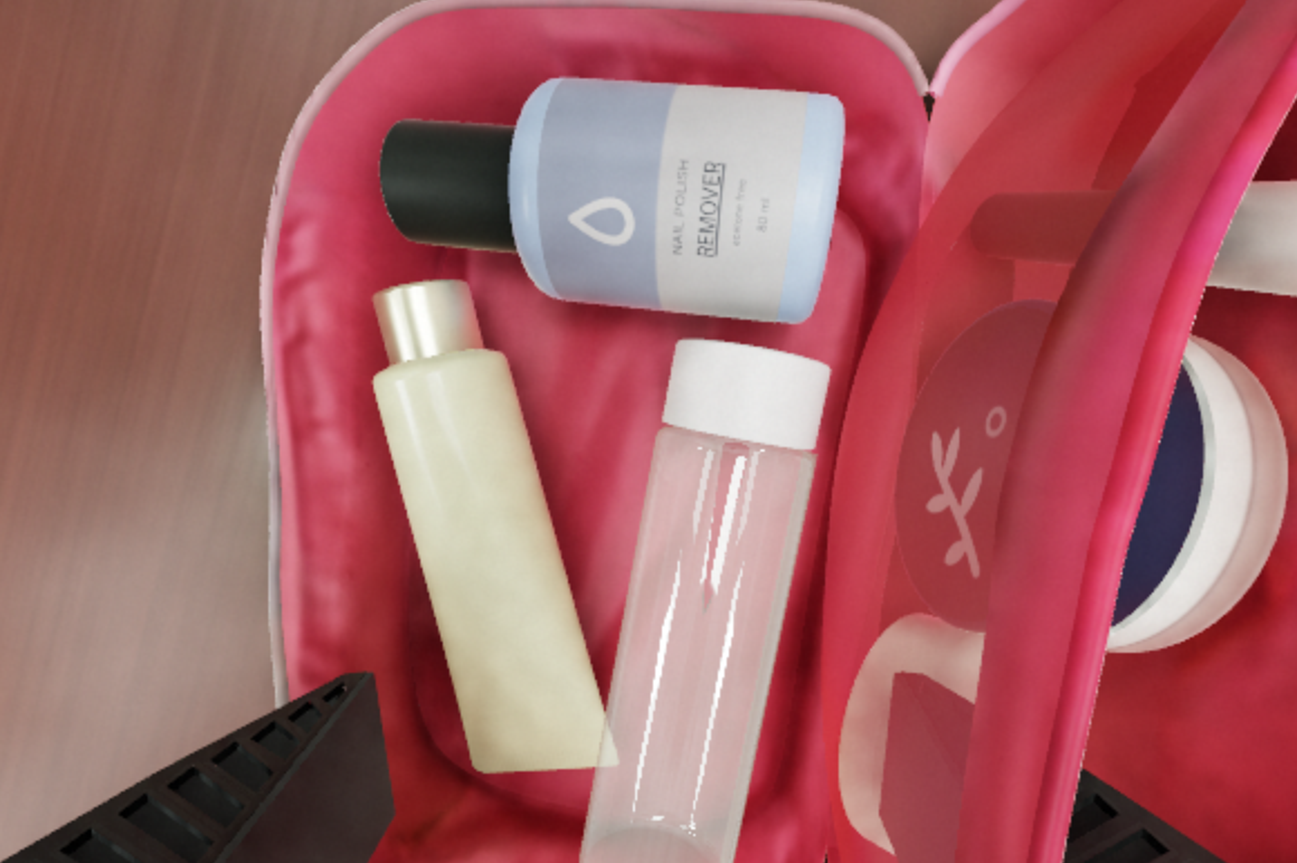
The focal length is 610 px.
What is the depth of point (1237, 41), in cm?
6.1
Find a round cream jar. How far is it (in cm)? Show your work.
Position in the image: (1246, 414)
Opposite edges: (1177, 643), (1250, 371)
Span in the image = √((1250 − 1177)² + (643 − 371)²) = 282 px
Physical span ≈ 3.9 cm
Distance = focal length × physical span / span in the image = 610 × 3.9 / 282 = 8.4 cm
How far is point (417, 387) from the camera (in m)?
0.135
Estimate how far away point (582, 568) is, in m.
0.165
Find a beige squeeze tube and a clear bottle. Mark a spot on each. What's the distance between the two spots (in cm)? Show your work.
Beige squeeze tube: at (524, 593), depth ≈ 15.0 cm
Clear bottle: at (680, 741), depth ≈ 12.7 cm
Offset across the image ≈ 4.6 cm
Depth offset = 15.0 − 12.7 = 2.3 cm
Total distance = √(offset across the image² + depth offset²) = √(4.6² + 2.3²) = 5.1 cm
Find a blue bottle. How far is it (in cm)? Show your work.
Position in the image: (625, 159)
Opposite edges: (510, 184), (833, 210)
Span in the image = √((833 − 510)² + (210 − 184)²) = 324 px
Physical span ≈ 6.1 cm
Distance = focal length × physical span / span in the image = 610 × 6.1 / 324 = 11.5 cm
